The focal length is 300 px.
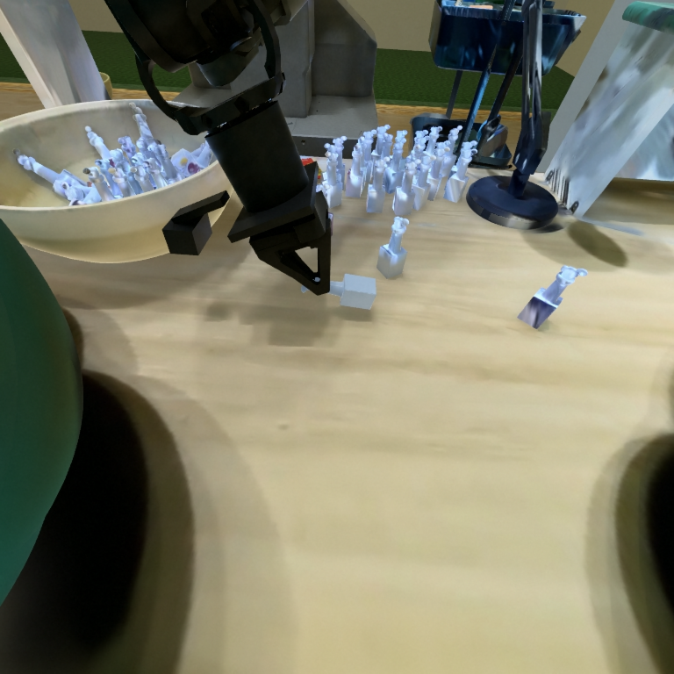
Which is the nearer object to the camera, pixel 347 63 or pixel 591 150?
pixel 591 150

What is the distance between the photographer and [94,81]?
1.506 feet

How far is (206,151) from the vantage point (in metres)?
0.402

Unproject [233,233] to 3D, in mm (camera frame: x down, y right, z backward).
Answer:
(-75, -75, -216)

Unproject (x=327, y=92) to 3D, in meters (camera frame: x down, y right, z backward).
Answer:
(-0.644, -0.024, -0.786)

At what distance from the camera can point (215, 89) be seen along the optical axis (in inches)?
30.85

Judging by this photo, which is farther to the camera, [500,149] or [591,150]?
[500,149]

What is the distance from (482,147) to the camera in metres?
0.719

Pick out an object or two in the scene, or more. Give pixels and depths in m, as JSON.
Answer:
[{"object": "tall rectangular block", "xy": [641, 64], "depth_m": 0.379}, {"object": "black desk lamp", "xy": [499, 207], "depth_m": 0.447}, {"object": "pale blue knobbed block", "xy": [538, 302], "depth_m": 0.312}]

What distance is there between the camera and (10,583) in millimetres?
126

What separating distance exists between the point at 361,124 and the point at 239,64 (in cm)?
58.2

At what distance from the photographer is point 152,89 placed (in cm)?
18.4

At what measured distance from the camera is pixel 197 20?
155 millimetres

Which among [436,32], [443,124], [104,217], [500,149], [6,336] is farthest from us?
[443,124]

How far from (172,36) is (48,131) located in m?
0.364

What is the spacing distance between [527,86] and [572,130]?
0.137 m

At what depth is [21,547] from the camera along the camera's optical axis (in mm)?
123

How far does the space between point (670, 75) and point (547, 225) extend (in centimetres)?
18.4
